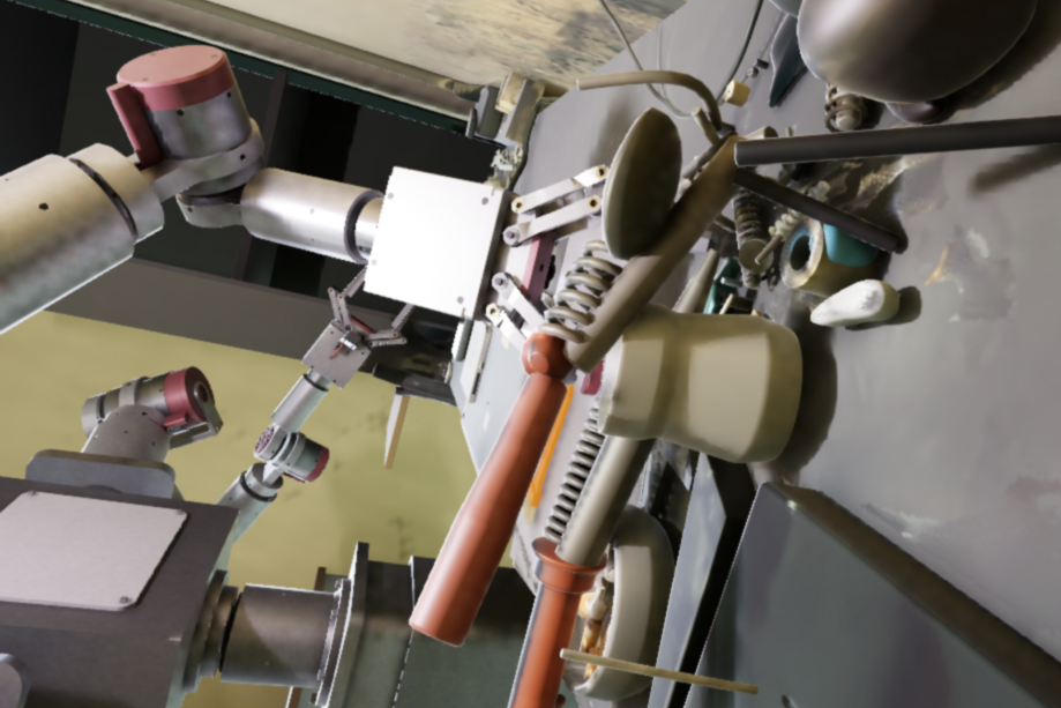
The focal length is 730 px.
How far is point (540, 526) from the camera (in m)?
0.647
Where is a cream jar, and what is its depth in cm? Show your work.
Position in the image: (703, 362)
Opposite edges: (690, 449), (713, 314)
Apparent span = sqrt((713 - 690)^2 + (449 - 314)^2) = 137 px
Physical span: about 5.9 cm
Distance = focal length * physical span / apparent span = 730 * 5.9 / 137 = 31.4 cm
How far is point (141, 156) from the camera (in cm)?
46.6
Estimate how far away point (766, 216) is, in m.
0.393
